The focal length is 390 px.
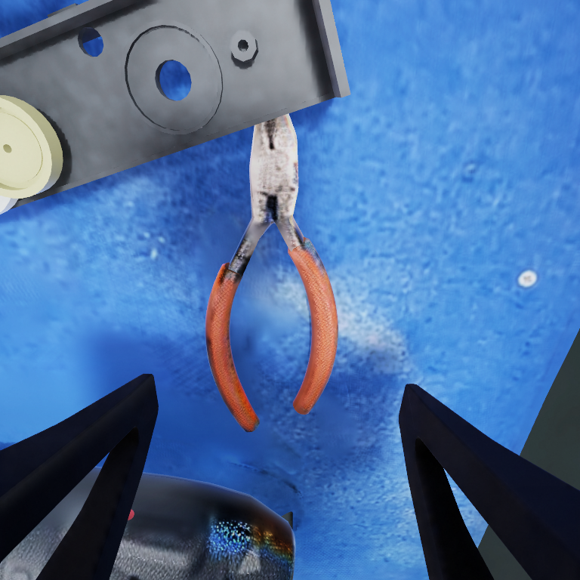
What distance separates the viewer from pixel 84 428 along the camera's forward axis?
2.99 inches

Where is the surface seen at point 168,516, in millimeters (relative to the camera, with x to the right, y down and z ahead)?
(-48, 90, 155)

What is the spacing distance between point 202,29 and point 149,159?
3.3 centimetres

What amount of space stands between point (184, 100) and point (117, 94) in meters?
0.016

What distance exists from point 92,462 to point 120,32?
0.095 m

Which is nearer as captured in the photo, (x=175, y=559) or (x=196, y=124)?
(x=196, y=124)

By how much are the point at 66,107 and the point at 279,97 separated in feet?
0.173

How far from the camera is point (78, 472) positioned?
7.4cm

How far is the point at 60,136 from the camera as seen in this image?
10.0 cm

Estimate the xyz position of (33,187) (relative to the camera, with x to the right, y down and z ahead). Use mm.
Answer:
(-63, -25, 95)

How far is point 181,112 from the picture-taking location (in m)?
0.097

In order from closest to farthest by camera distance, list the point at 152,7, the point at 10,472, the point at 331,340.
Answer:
the point at 10,472, the point at 152,7, the point at 331,340

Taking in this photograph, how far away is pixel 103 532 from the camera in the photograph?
8.7 centimetres

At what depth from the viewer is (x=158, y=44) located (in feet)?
0.296

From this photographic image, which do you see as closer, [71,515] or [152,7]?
[152,7]

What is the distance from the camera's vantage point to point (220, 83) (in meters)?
0.092

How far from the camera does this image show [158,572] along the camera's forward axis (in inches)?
5.70
